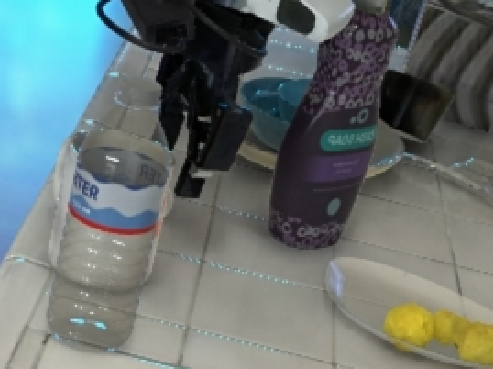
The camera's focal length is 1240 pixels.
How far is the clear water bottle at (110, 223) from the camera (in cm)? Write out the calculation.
Real size ≈ 17.9 cm
Opposite edges: (84, 352), (135, 104)
Apparent size = √((135 - 84)² + (352 - 104)²) = 253 px
Depth = focal length · real size / apparent size = 1240 · 17.9 / 253 = 87.7 cm
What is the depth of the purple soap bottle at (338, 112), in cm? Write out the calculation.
Real size ≈ 21.5 cm
Opposite edges: (294, 247), (372, 13)
Apparent size = √((372 - 294)² + (247 - 13)²) = 247 px
Depth = focal length · real size / apparent size = 1240 · 21.5 / 247 = 107.9 cm
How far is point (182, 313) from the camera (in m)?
0.94
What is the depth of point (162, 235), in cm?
105.5
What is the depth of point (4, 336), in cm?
86.4
